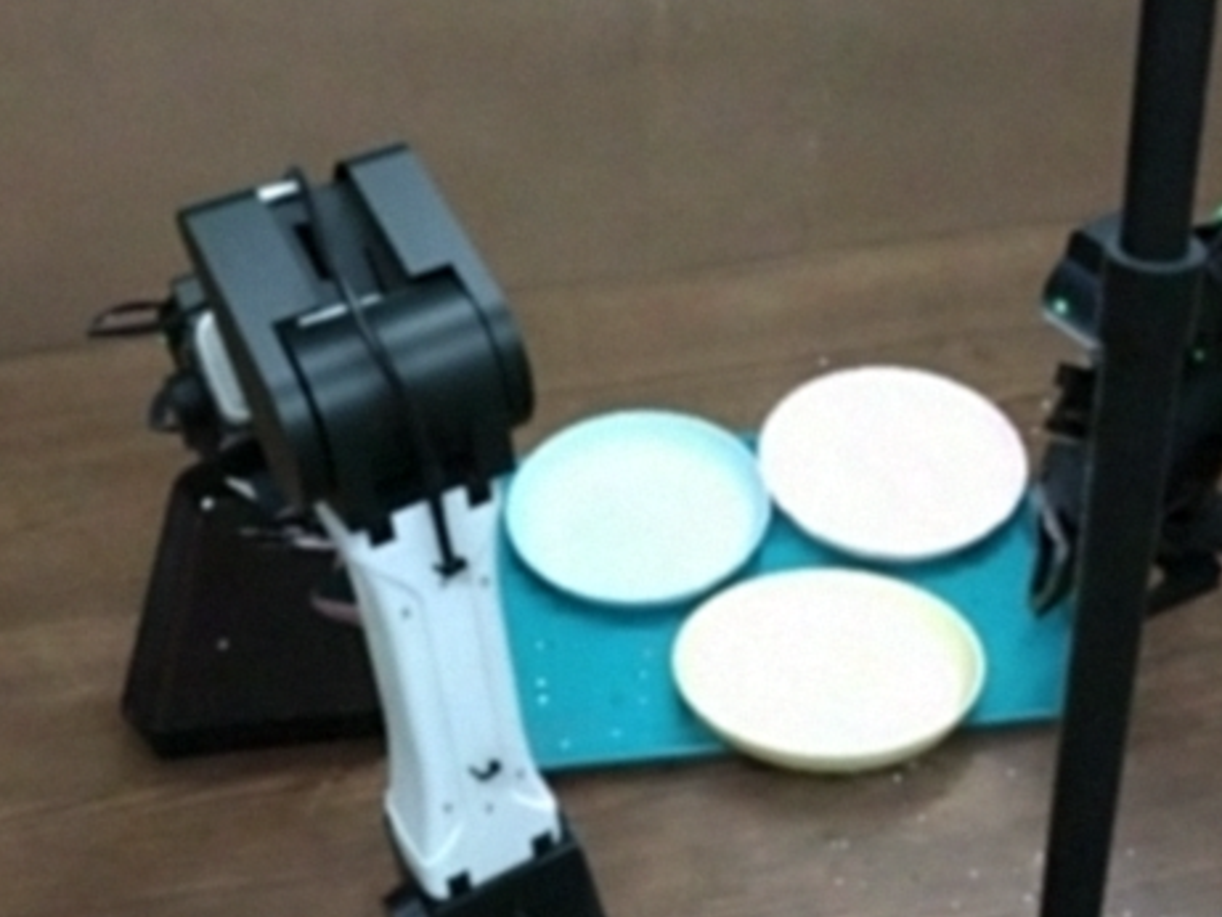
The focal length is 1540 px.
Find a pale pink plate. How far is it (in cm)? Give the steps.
Pixel: (937, 438)
Edges: (760, 465), (1025, 465)
Size in pixels = 1025 - 760 = 265 px
True size ≈ 18.4 cm
Depth = focal length * true size / size in pixels = 1540 * 18.4 / 265 = 106.9 cm
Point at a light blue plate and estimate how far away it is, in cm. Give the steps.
Pixel: (677, 496)
Edges: (506, 511), (768, 511)
Size in pixels = 768 - 506 = 262 px
True size ≈ 18.4 cm
Depth = focal length * true size / size in pixels = 1540 * 18.4 / 262 = 108.2 cm
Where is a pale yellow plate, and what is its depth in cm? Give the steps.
Pixel: (756, 671)
Edges: (675, 670), (982, 670)
Size in pixels = 982 - 675 = 307 px
True size ≈ 18.3 cm
Depth = focal length * true size / size in pixels = 1540 * 18.3 / 307 = 91.8 cm
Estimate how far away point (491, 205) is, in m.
1.342
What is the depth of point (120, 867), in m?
0.889
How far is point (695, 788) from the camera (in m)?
0.901
